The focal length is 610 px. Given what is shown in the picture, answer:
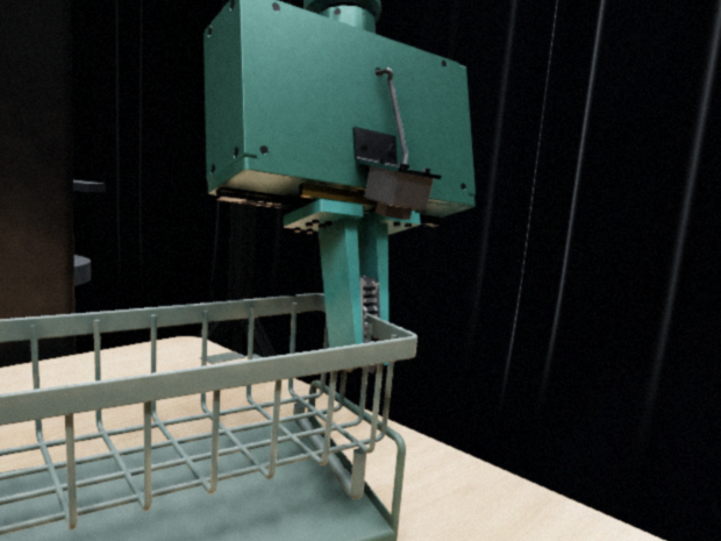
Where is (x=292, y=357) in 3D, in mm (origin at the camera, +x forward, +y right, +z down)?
(245, -28, 36)

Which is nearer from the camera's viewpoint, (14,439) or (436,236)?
(14,439)

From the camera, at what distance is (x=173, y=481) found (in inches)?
11.71

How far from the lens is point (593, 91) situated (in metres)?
1.39

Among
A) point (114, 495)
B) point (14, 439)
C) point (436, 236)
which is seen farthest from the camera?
point (436, 236)

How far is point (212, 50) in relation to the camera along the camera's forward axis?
12.12 inches

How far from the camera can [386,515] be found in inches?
12.09

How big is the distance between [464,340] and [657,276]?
0.54 meters

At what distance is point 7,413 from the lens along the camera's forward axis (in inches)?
7.32

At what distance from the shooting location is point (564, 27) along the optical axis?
143.8cm

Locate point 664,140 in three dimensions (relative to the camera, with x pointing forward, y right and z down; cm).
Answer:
(133.1, 64.3, -27.4)

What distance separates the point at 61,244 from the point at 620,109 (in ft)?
3.94

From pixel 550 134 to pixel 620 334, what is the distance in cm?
49.4

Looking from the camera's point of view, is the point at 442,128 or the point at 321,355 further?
the point at 442,128

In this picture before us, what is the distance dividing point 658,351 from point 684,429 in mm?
167

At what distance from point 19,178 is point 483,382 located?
1.35 m

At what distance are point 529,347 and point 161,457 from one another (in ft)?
4.49

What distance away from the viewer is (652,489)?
50.52 inches

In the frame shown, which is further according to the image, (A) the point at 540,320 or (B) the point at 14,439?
(A) the point at 540,320

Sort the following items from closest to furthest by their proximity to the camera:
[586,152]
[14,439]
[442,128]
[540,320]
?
[442,128], [14,439], [586,152], [540,320]

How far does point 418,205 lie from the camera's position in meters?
0.30

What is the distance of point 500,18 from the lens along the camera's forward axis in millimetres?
1601

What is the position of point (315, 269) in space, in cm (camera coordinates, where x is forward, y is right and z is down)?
(214.9, -15.9, -0.3)
